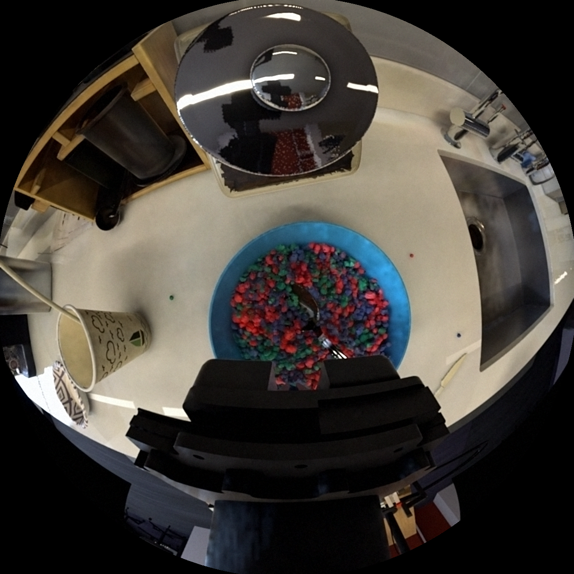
### If I'm looking through this camera, how far away is the patterned paper cup @ <95, 357>?
About 11.3 cm.

### If I'm looking through this camera, how far away is pixel <460, 401>?
About 21.0 cm.

### If I'm looking through this camera, how far away is the black cylindrical container @ <144, 138>?
About 13.5 cm.

### If I'm looking through this camera, how far away is the blue bowl @ <395, 292>?
About 16.5 cm.

### If I'm looking through this camera, how far away is pixel <178, 198>?
About 22.9 cm.

### If I'm looking through this camera, how far away is pixel <213, 152>?
About 9.8 cm.

### Estimate depth: pixel <325, 239>.
About 17.6 cm.

